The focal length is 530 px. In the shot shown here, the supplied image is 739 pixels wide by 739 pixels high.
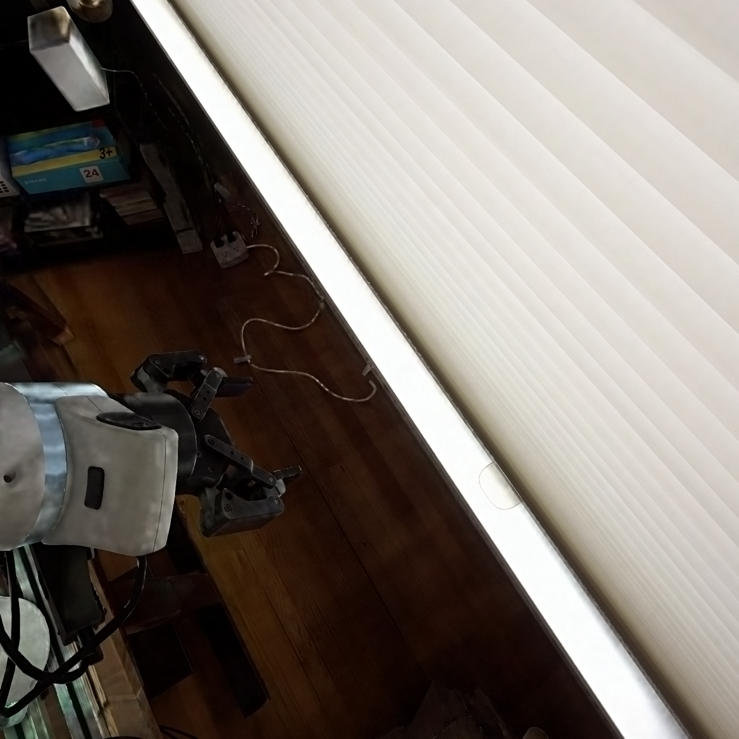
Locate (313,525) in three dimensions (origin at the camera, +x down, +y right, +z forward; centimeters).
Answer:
(44.6, -16.0, 150.8)

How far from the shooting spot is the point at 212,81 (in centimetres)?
105.2

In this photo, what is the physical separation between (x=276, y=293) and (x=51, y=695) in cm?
125.3

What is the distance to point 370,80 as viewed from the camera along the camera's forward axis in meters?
0.328

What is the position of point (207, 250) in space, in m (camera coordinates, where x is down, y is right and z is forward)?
(-0.414, -0.563, 1.827)

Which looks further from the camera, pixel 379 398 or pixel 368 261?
pixel 379 398

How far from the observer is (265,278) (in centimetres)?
178.4

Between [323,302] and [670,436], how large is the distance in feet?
5.037

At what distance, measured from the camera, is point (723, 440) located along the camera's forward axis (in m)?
0.240

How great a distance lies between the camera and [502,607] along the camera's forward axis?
56.11 inches

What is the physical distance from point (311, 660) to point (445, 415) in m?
0.955

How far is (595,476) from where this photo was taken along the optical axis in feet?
1.230

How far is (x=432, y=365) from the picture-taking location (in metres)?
0.621

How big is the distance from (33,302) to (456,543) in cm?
142.2

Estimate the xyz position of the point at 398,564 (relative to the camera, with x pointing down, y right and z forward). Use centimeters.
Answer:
(54.4, 8.1, 146.8)

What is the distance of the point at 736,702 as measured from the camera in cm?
37.8

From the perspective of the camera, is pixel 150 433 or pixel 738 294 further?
pixel 150 433

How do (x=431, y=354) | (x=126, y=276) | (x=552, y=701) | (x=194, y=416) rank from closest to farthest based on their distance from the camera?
(x=194, y=416)
(x=431, y=354)
(x=552, y=701)
(x=126, y=276)

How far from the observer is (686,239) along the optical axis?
0.652ft

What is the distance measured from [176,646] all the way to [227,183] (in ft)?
4.920

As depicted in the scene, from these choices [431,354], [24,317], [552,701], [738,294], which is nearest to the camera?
[738,294]

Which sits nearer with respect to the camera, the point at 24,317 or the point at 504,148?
the point at 504,148

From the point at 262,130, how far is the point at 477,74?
0.596 metres
